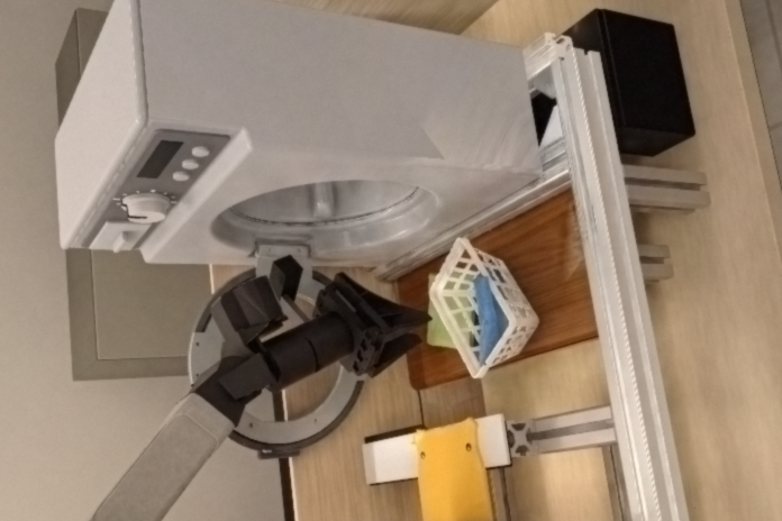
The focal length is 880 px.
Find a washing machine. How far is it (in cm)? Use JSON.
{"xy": [212, 76], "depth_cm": 78.9}
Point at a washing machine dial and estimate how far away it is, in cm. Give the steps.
Location: (146, 207)
Edge pixels: (122, 208), (167, 208)
Size in the image = 167 - 122 = 45 px
Real size ≈ 4.7 cm
Distance from the camera = focal length * real size / size in the image = 880 * 4.7 / 45 = 91.9 cm
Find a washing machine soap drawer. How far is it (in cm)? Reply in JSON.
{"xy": [111, 230], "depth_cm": 99.5}
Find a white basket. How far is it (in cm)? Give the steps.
Location: (523, 312)
Edge pixels: (447, 254), (511, 357)
Size in the image = sqrt((511 - 447)^2 + (357 - 254)^2) = 121 px
Real size ≈ 14.9 cm
Distance from the camera = focal length * real size / size in the image = 880 * 14.9 / 121 = 108.4 cm
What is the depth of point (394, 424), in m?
1.268
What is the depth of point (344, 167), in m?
0.869
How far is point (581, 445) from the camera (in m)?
0.926
